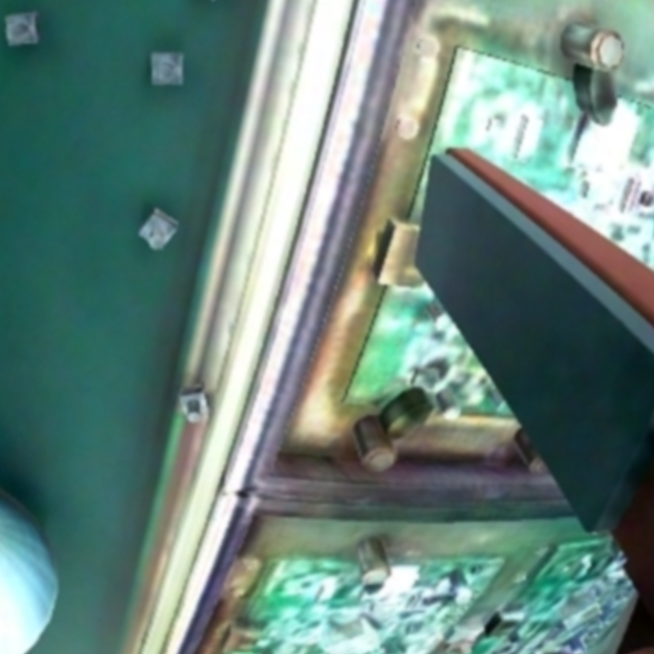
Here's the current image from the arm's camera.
### Which one is more in the foreground, the point at (20, 418) or the point at (463, 394)?
The point at (20, 418)

### Quick check: how far is the point at (164, 646) from the point at (492, 146)?
21.8 centimeters

### Give the depth of the point at (492, 146) relative to the camera.
14.7 centimeters

### Does the point at (324, 383) appear closer to the camera than the point at (164, 646) in this picture?
Yep

### I'd like to know the distance between the point at (463, 394) and the point at (324, 383).
4.3 centimeters

### What's the depth of the point at (192, 602) in this frame?
20.5 centimeters

### How far away from the viewer does the point at (266, 544) sit?
20.9 centimeters

